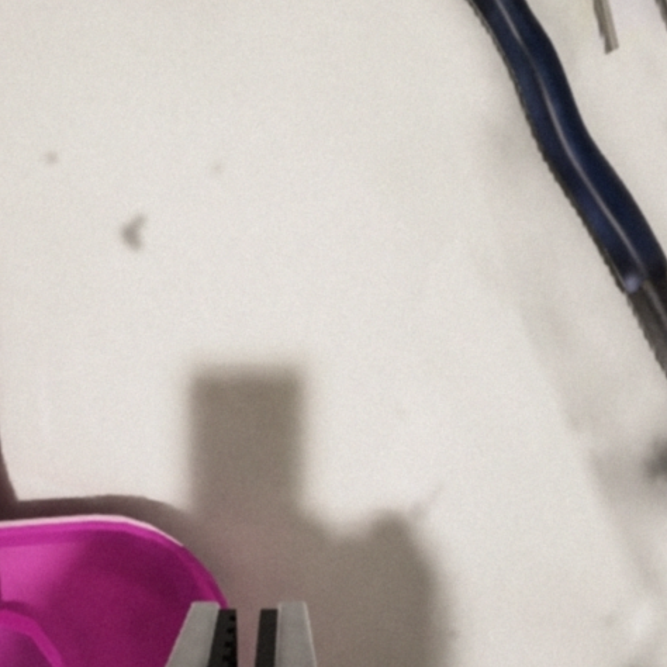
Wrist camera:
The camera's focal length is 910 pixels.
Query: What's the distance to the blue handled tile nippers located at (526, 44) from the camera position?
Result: about 22.4 cm
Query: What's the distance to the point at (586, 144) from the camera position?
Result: about 22.8 cm
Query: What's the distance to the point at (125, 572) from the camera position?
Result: about 20.8 cm
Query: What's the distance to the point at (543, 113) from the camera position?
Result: about 22.6 cm
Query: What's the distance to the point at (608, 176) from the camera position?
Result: about 22.9 cm
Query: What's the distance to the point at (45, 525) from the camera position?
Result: about 18.3 cm
